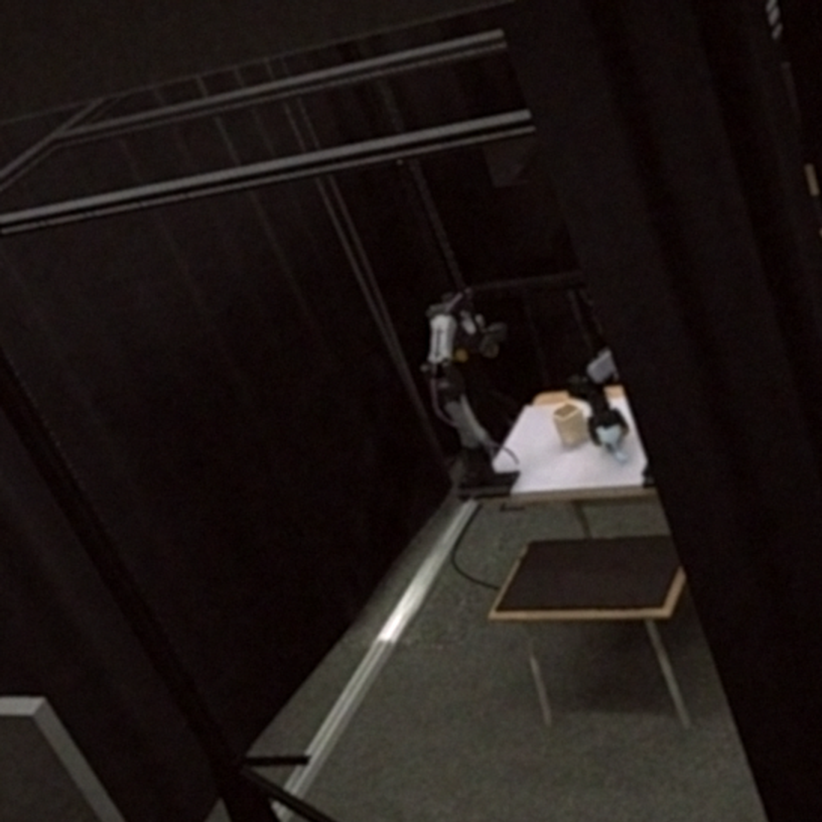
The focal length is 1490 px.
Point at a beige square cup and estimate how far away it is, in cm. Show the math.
Location: (568, 417)
Edges: (563, 403), (578, 443)
Apparent size = sqrt((578 - 563)**2 + (443 - 403)**2) = 43 px
Real size ~ 13.7 cm
Depth = focal length * real size / apparent size = 1490 * 13.7 / 43 = 474.7 cm
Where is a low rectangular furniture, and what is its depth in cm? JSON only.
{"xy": [572, 571], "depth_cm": 452.7}
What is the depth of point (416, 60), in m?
3.465
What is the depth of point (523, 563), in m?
4.649
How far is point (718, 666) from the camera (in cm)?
256.9
